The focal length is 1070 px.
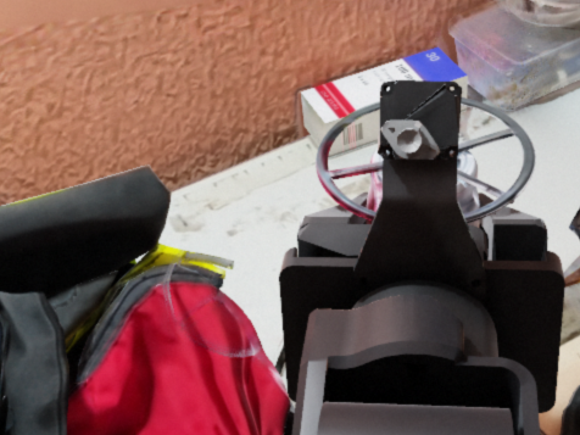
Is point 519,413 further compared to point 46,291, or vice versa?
point 46,291

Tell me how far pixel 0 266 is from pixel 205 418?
0.12 metres

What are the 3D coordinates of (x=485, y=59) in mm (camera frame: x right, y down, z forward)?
(137, -111, 750)

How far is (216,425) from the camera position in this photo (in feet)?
1.64

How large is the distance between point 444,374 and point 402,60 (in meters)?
0.47

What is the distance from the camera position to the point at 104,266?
0.52m

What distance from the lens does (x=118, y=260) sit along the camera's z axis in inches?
20.67

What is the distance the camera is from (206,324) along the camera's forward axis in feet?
1.69

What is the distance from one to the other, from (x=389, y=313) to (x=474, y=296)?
42 mm

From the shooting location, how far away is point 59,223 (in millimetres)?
496

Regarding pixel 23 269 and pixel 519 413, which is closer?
pixel 519 413

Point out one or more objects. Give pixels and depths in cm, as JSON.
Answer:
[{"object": "clear plastic tub", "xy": [516, 82], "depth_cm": 75.4}]

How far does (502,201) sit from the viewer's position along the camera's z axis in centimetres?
41.8

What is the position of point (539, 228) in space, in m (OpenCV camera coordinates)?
(0.093, 0.004, 0.401)

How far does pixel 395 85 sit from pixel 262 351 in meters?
0.22

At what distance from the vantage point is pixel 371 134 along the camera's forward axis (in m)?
0.76

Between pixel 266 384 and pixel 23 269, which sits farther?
pixel 266 384

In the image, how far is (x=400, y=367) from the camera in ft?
1.13
